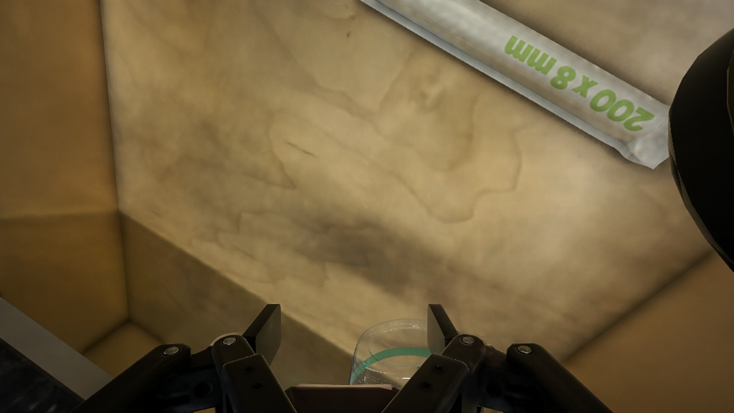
Please identify which of the point at (185,343) and the white wrapped straw at (570,92) is nearest the camera.
A: the white wrapped straw at (570,92)
B: the point at (185,343)
-> A: the white wrapped straw at (570,92)
Work out which of the point at (353,305) and the point at (662,177) is closer to the camera.
A: the point at (662,177)
B: the point at (353,305)
-> A: the point at (662,177)
Give me the depth of the point at (176,149).
A: 32.5 cm
B: 20.8 cm
C: 13.3 cm
D: 8.5 cm
-> B: 20.8 cm
quick check: the point at (596,387) or the point at (697,403) closer to cam?
A: the point at (697,403)
B: the point at (596,387)
-> A: the point at (697,403)
At what distance from the camera does the point at (544,317) appear?
A: 16.4 cm
B: 6.9 cm
C: 4.5 cm
D: 10.7 cm
-> A: 16.4 cm
If you measured straight from the point at (185,343) to the white wrapped straw at (570,92) with a ruler, what would you get?
A: 38.0 cm
B: 55.8 cm
C: 82.0 cm
D: 120.4 cm
-> A: 38.0 cm
